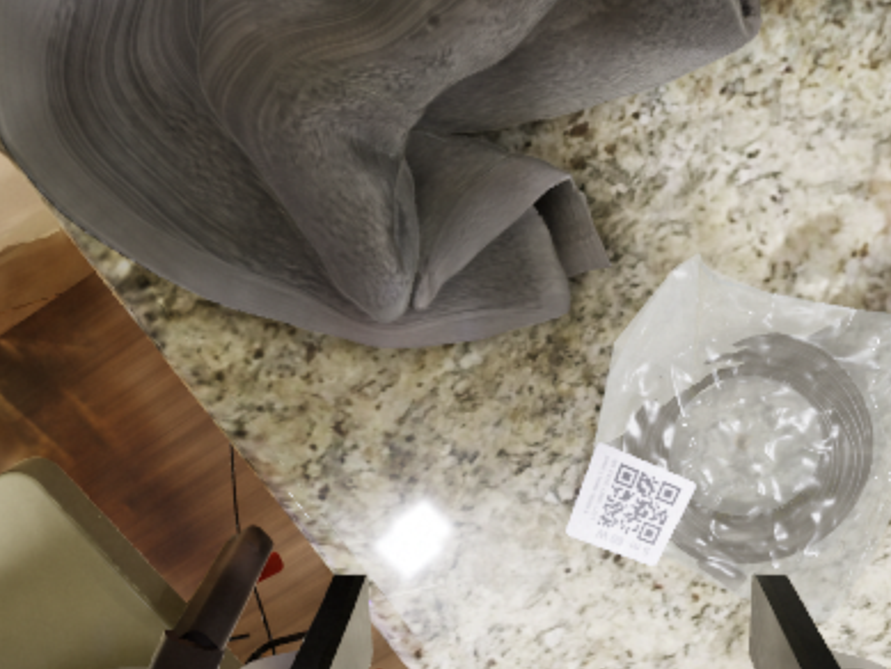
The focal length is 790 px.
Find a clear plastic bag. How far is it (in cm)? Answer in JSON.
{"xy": [724, 491], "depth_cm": 40.8}
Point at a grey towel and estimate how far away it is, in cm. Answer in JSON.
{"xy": [237, 127], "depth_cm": 29.8}
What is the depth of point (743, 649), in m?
0.446
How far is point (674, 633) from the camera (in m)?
0.443
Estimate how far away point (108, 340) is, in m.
1.263
